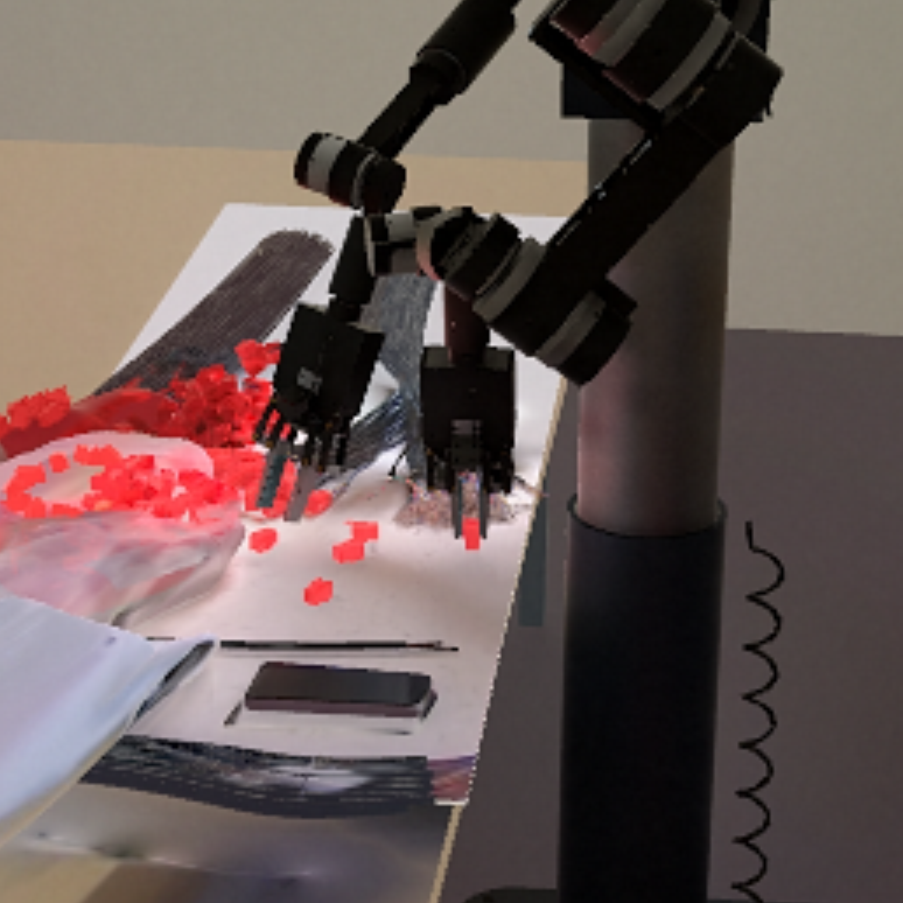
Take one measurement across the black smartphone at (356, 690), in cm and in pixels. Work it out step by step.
Real span ≈ 16.6 cm
Opposite edges: (252, 685), (429, 694)
Apparent span = sqrt((429 - 252)^2 + (694 - 685)^2) = 177 px
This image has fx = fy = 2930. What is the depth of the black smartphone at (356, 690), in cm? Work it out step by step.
Depth = focal length * real span / apparent span = 2930 * 16.6 / 177 = 274.8 cm
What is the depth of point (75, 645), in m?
2.676
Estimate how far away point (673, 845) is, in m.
2.951
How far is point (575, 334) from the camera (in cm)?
241.5
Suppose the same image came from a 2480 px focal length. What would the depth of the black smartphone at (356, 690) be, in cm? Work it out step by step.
Depth = focal length * real span / apparent span = 2480 * 16.6 / 177 = 232.6 cm
